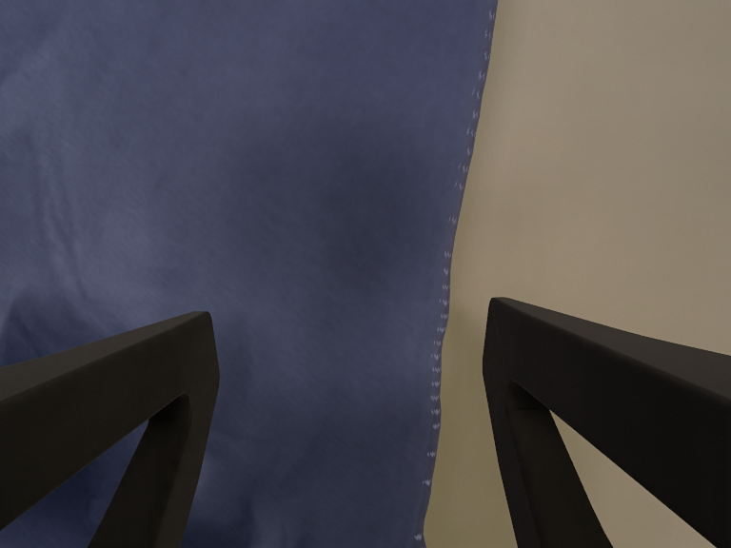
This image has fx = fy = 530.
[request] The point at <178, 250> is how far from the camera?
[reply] 12 cm.
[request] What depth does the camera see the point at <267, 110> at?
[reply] 11 cm.
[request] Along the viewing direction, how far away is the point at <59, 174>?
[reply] 13 cm.
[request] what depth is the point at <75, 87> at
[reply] 12 cm.
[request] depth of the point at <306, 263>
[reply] 11 cm.
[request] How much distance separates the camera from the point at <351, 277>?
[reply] 11 cm.
